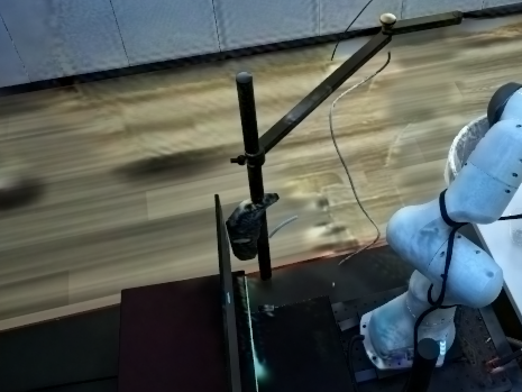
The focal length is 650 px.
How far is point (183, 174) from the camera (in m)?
2.863
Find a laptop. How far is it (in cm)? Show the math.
Location: (203, 391)
Opposite edges: (119, 338), (251, 328)
Size in the image = √((251 - 119)² + (338 - 328)²) = 132 px
Real size ≈ 29.3 cm
Depth = focal length × real size / size in the image = 650 × 29.3 / 132 = 144.3 cm
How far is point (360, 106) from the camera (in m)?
3.163
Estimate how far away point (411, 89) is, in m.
3.248
